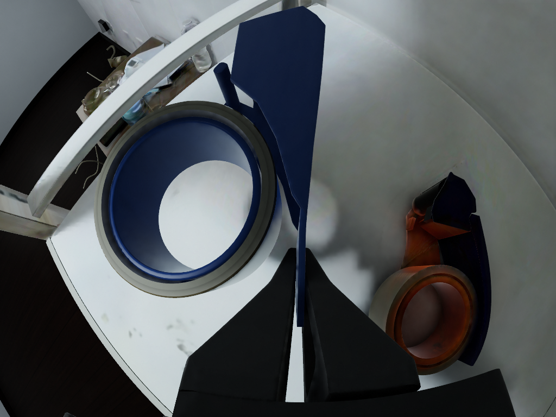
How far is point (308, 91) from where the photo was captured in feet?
0.31

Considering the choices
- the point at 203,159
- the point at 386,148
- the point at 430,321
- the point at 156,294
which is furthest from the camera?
the point at 386,148

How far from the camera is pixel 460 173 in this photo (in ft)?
0.76

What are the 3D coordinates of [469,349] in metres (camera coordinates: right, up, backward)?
(0.159, -0.117, -0.151)

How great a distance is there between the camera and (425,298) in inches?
8.08

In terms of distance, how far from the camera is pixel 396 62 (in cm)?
26.8

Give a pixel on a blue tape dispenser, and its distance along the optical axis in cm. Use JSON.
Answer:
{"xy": [283, 88], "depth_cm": 9.5}

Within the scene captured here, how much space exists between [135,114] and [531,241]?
86.2 centimetres

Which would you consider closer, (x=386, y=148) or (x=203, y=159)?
(x=203, y=159)

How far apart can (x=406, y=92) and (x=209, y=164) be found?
238mm

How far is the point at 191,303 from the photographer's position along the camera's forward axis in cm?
21.4

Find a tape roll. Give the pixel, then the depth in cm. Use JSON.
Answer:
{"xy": [254, 245], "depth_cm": 9.2}

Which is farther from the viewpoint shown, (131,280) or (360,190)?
(360,190)

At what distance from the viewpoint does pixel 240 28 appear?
10.5 centimetres

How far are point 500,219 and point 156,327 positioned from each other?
1.256 ft

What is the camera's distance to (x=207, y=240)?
227mm

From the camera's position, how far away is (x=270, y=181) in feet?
0.32

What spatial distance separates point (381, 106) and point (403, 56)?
10.4 cm

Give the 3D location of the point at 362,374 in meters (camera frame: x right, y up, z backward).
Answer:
(0.016, -0.031, -0.040)
